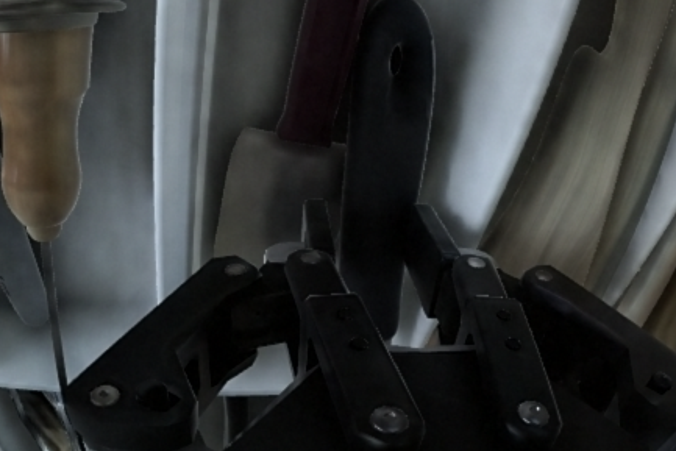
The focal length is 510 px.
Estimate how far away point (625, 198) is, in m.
0.163
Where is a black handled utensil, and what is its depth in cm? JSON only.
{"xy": [373, 184], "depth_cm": 15.5}
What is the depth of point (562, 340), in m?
0.120
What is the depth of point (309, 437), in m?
0.077
